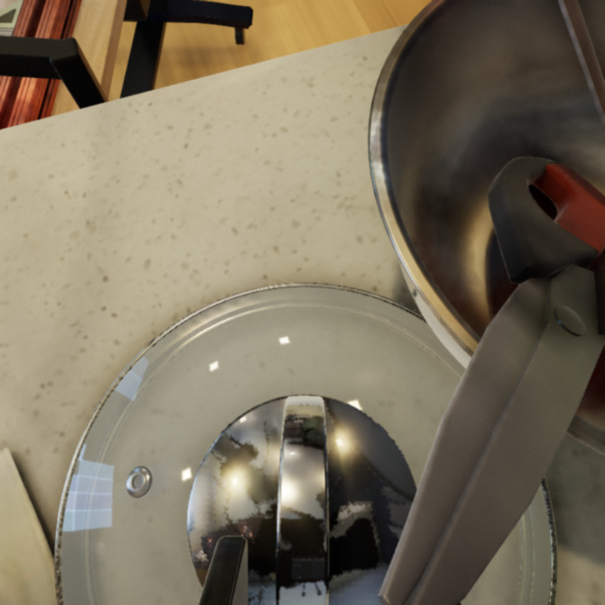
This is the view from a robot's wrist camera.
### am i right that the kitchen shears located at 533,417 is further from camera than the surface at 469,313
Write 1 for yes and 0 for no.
0

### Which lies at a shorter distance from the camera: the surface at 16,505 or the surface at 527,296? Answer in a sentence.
The nearer one is the surface at 527,296.

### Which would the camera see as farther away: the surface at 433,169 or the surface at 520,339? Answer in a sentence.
The surface at 433,169 is further.

